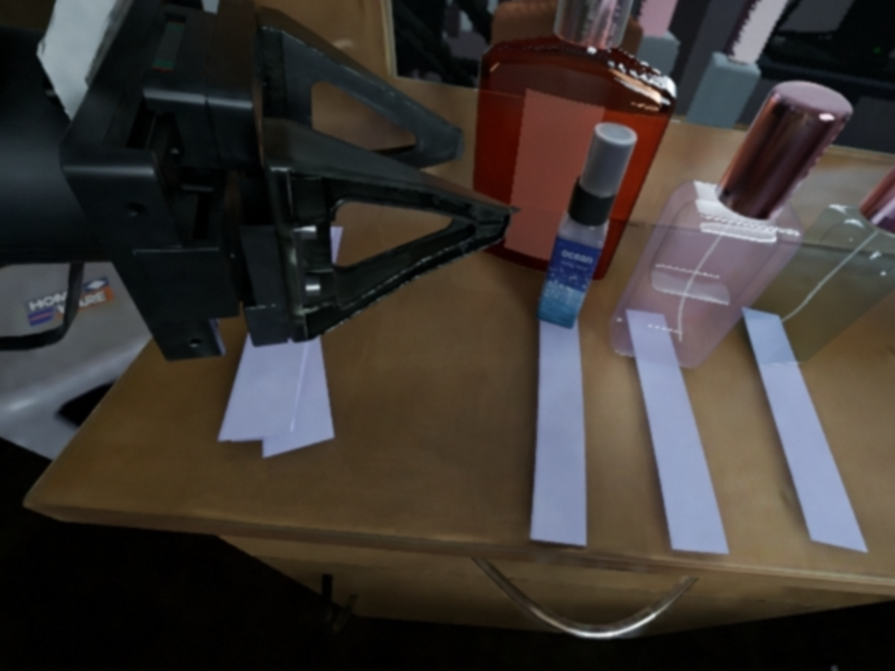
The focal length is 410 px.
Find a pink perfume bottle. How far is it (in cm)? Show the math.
Pixel: (701, 284)
Edges: (643, 248), (754, 301)
Span in the image = sqrt((754 - 643)^2 + (301 - 248)^2) = 123 px
True span: about 4.0 cm
Distance from the camera = focal length * true span / span in the image = 410 * 4.0 / 123 = 13.3 cm
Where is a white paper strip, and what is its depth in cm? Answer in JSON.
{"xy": [551, 481], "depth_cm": 13.4}
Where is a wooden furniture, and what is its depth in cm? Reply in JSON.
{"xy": [365, 588], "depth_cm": 33.1}
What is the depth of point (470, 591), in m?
0.308
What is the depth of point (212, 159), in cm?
10.2
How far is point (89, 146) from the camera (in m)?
0.070
